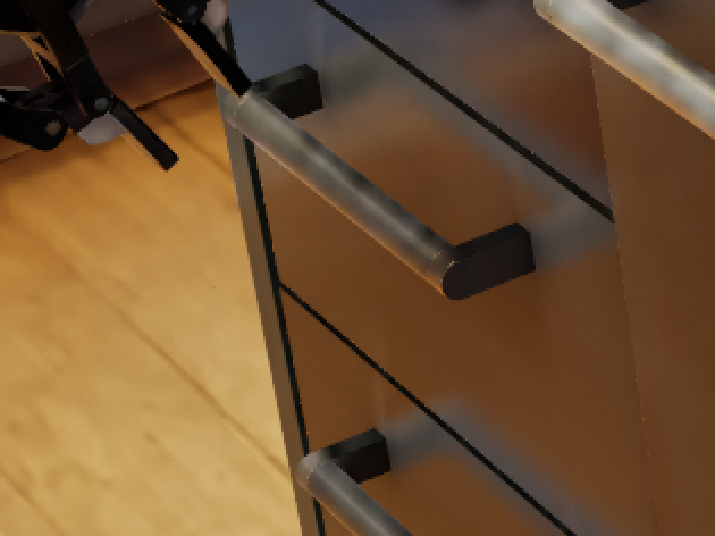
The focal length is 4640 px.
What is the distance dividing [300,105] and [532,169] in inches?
6.70

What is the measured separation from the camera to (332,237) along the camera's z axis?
173.4 cm

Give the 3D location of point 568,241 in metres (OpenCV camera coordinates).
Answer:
(0.069, -0.009, 1.527)

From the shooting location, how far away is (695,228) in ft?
4.636

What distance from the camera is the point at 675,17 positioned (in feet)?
4.501

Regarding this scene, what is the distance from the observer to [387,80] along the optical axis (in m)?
1.625

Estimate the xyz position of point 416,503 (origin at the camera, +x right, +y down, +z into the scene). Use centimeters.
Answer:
(2.2, 8.9, 175.3)

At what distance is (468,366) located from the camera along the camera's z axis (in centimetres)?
165.2

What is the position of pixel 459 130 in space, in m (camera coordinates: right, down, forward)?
(0.035, -0.047, 1.579)

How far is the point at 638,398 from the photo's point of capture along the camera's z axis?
4.987 feet

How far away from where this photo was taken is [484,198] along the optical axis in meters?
1.581

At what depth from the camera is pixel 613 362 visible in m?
1.528

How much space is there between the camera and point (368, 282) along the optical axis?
1.715 metres
